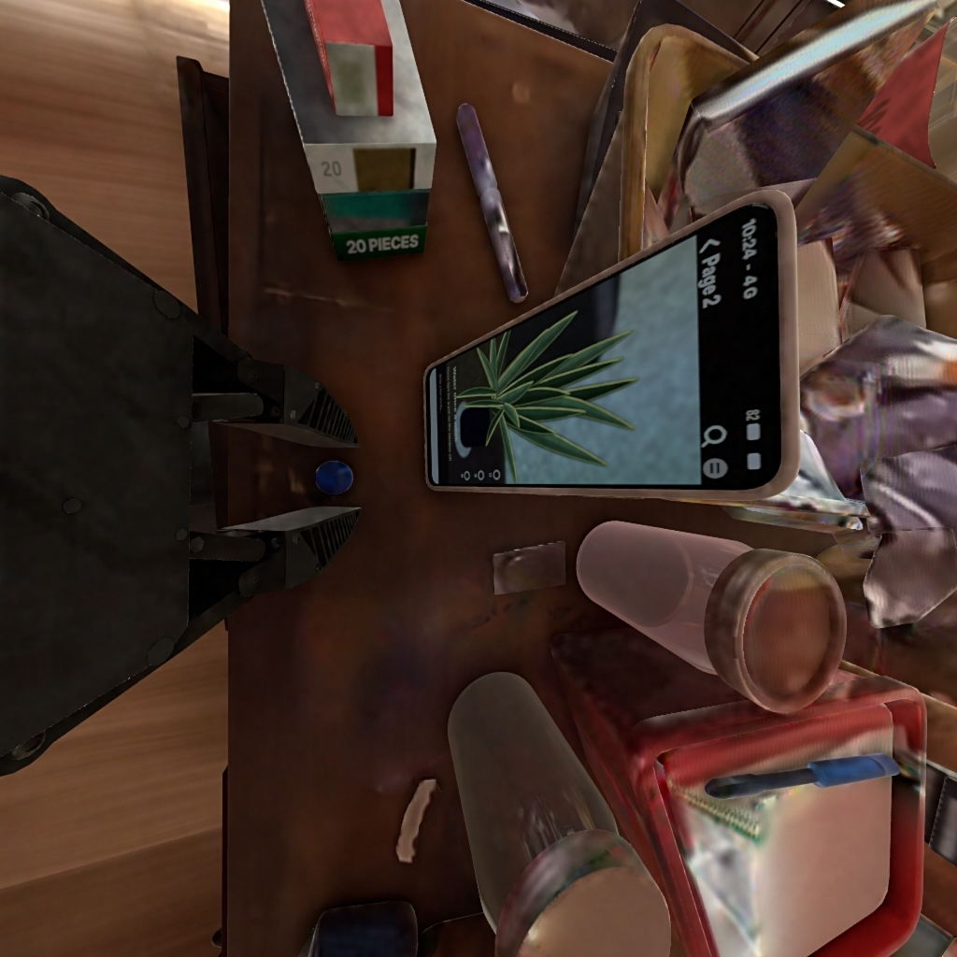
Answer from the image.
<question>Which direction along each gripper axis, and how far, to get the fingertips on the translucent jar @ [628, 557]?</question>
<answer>Move 16.7 centimetres to the right, 4.7 centimetres down and 1.8 centimetres forward.</answer>
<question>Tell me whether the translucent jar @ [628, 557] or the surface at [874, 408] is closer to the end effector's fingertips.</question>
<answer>The translucent jar @ [628, 557].</answer>
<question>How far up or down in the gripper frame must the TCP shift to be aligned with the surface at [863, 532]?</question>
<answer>2.9 centimetres down relative to the gripper axis.</answer>
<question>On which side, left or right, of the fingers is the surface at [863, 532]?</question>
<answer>Going by the photo, right.</answer>
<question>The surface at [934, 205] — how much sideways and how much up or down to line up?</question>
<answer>32.9 centimetres to the right and 14.9 centimetres up.</answer>
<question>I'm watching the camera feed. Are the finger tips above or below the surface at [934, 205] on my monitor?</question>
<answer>The finger tips appear below the surface at [934, 205] in the frame.</answer>
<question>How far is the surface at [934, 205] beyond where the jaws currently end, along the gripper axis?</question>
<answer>Looks like 2.2 centimetres.</answer>
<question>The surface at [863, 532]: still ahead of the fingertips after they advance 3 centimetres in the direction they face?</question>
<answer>no</answer>
